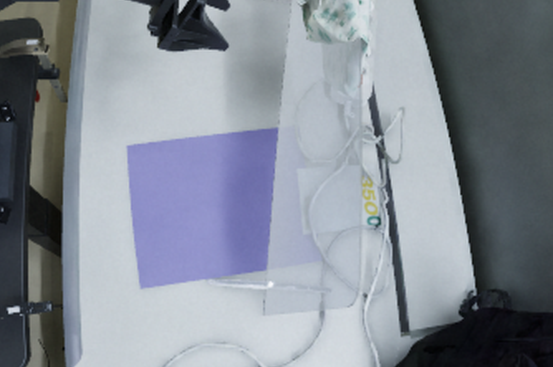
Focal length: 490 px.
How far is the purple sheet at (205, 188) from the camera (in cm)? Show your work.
Real span ≈ 25.7 cm
Edges: (200, 135), (216, 277)
Span in the image = √((216 - 200)² + (277 - 135)²) = 143 px
Distance = focal length · real span / span in the image = 490 · 25.7 / 143 = 88.1 cm
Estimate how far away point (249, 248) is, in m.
0.830
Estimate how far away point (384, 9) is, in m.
1.029
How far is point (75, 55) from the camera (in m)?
0.909
